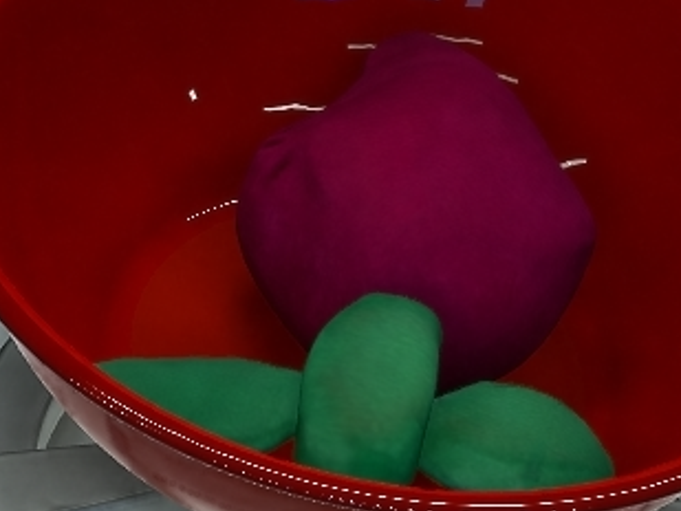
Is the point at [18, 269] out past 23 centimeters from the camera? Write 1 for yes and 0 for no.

1

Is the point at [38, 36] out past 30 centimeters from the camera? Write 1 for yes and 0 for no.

1

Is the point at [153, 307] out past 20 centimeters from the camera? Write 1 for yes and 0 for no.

1

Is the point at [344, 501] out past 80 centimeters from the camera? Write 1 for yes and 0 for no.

0

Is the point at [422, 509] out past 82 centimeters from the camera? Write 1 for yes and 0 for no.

0

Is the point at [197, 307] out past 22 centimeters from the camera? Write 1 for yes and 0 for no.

1

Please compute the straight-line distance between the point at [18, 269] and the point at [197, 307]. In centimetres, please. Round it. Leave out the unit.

4

